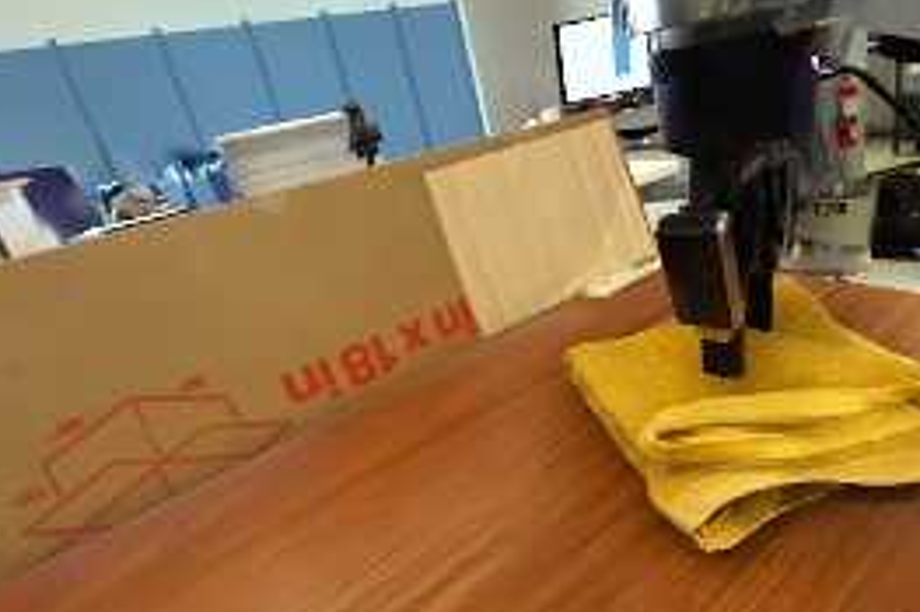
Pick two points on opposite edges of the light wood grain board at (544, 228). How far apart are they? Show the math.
Physical size ≈ 14.8 cm
Edges: (514, 146), (570, 297)
Size in pixels = √((570 - 514)² + (297 - 146)²) = 161 px
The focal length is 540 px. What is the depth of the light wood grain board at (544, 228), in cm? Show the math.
Depth = focal length · physical size / size in pixels = 540 · 14.8 / 161 = 49.6 cm
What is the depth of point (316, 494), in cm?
30.9
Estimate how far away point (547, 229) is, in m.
0.509
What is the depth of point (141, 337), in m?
0.345
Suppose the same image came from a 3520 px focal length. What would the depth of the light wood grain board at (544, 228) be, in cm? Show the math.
Depth = focal length · physical size / size in pixels = 3520 · 14.8 / 161 = 323.6 cm
